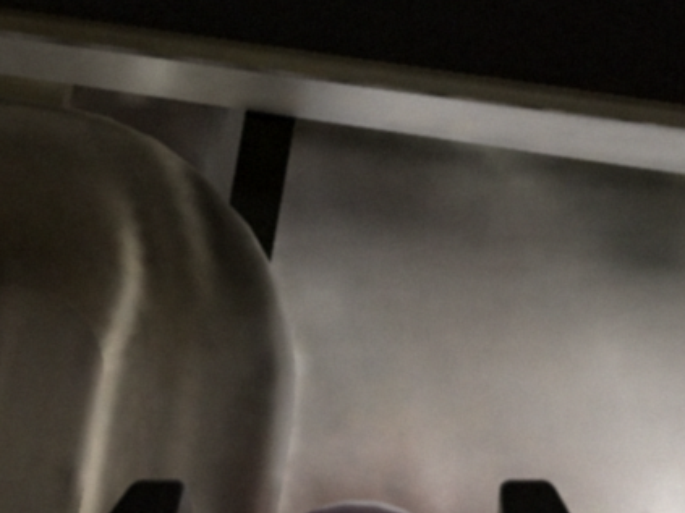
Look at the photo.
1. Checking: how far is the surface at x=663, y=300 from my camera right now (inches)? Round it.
around 7 in
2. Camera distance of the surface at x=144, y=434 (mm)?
around 160 mm
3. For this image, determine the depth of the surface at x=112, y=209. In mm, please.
around 163 mm
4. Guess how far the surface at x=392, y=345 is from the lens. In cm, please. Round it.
around 17 cm
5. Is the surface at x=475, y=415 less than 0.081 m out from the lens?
no
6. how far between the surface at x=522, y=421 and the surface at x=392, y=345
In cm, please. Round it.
around 2 cm
